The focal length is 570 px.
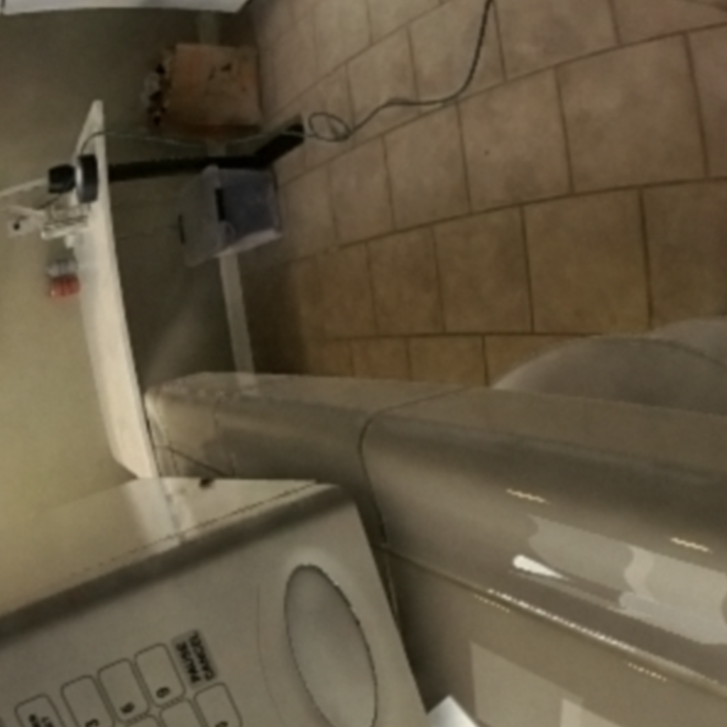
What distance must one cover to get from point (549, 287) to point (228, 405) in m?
1.041

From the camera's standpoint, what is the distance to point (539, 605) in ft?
0.488

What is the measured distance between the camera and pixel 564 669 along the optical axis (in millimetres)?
143

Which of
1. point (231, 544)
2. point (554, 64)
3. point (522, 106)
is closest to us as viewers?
point (231, 544)

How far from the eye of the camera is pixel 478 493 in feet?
0.515

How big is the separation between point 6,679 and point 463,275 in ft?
4.582

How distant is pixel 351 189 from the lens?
1.765 m

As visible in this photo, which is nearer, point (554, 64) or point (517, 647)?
point (517, 647)

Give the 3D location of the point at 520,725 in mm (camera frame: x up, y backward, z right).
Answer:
(-124, -163, 54)

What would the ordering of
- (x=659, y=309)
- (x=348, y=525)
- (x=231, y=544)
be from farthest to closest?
(x=659, y=309) > (x=348, y=525) > (x=231, y=544)

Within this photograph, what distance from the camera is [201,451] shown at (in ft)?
1.275

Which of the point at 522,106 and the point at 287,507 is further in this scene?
the point at 522,106

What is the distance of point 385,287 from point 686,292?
927 millimetres

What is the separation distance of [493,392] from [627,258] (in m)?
0.976

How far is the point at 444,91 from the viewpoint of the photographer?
137.2 centimetres

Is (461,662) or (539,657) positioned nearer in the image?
(539,657)

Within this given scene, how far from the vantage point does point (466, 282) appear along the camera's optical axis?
143.0 cm

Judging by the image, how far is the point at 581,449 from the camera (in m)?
0.136

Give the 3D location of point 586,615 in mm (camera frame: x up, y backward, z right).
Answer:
(-67, -134, 60)

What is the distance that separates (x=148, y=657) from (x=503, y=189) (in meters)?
1.302

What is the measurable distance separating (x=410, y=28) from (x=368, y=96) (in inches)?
10.19

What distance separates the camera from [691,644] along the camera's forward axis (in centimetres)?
10.7

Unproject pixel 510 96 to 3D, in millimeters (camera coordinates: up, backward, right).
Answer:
(637, -1209, 314)
